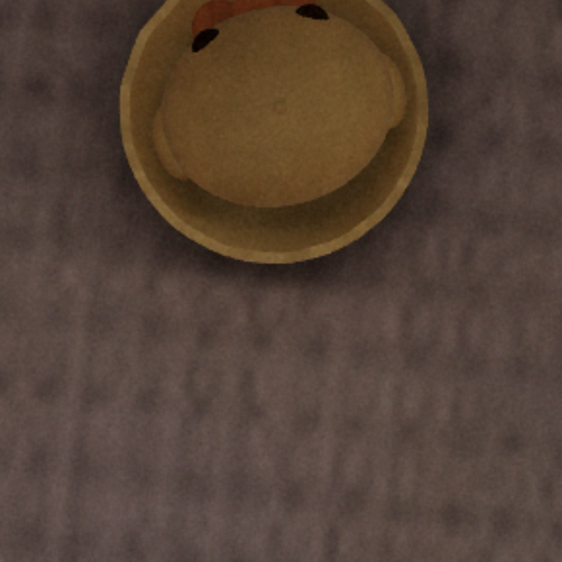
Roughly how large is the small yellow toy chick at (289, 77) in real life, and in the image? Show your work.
Actual size ≈ 3.2 cm
Edges: (205, 189), (336, 16)
Size in pixels = √((336 - 205)² + (189 - 16)²) = 217 px
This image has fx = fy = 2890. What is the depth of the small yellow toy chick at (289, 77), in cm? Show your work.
Depth = focal length · actual size / size in pixels = 2890 · 3.2 / 217 = 42.6 cm
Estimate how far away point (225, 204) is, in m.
0.448
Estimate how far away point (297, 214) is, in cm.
44.8
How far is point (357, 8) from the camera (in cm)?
44.5
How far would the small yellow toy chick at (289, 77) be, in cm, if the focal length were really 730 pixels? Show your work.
Depth = focal length · actual size / size in pixels = 730 · 3.2 / 217 = 10.8 cm
